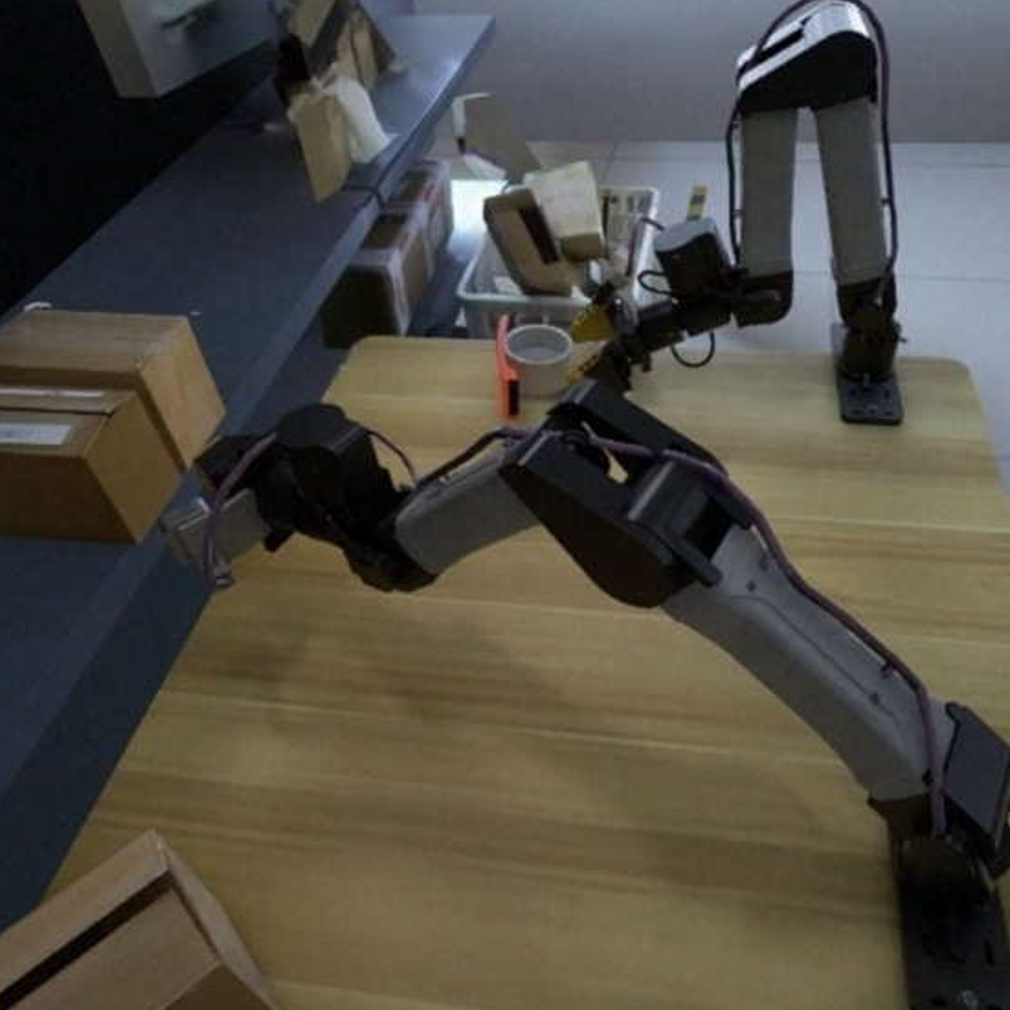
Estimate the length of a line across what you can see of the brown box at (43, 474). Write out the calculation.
Actual size ≈ 15.4 cm
Endpoints: (40, 539), (49, 386)
Apparent size = √((49 − 40)² + (539 − 386)²) = 153 px
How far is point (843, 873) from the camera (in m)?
0.631
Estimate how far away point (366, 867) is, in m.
0.653
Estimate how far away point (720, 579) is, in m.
0.495
